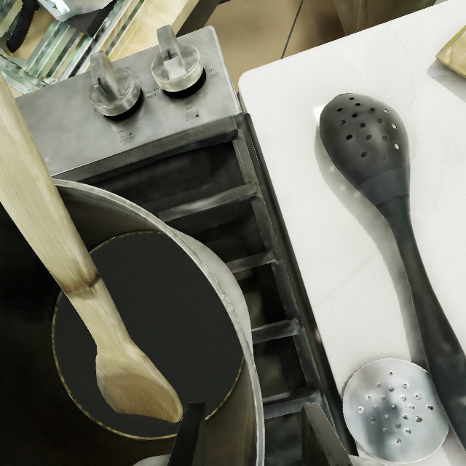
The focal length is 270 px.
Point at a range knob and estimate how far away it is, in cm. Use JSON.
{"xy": [108, 79], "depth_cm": 25.1}
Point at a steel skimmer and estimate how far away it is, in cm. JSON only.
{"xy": [432, 435], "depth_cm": 22.5}
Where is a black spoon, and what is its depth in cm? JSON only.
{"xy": [373, 185], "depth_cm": 22.1}
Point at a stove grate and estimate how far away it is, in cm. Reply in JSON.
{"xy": [215, 132], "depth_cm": 23.6}
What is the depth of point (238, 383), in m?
0.200
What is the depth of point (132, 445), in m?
0.203
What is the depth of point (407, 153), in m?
0.223
